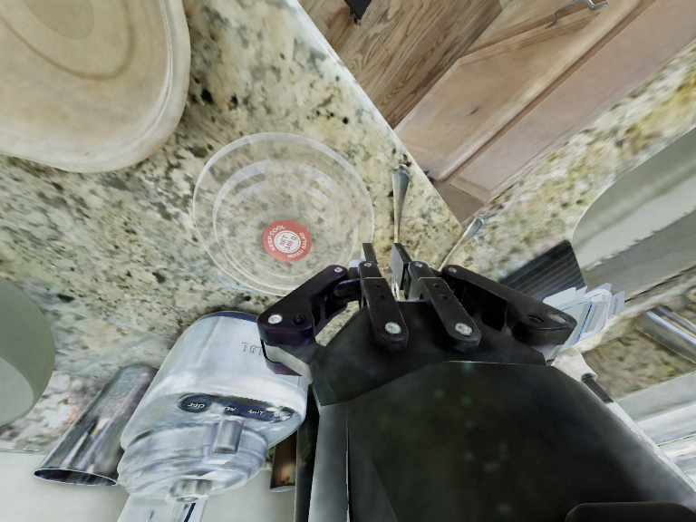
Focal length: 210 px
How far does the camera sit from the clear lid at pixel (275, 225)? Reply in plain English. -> The clear lid at pixel (275, 225) lies at roughly 21.9 cm from the camera.
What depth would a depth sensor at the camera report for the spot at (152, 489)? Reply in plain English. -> In this image, the depth of the spot at (152, 489) is roughly 26.6 cm.
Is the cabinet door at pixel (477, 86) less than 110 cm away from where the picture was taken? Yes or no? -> yes
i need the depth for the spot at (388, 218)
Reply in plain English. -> By my estimate, the spot at (388, 218) is 27.6 cm from the camera.
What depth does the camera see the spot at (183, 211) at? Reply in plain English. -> Along the camera's viewing axis, the spot at (183, 211) is 23.9 cm out.
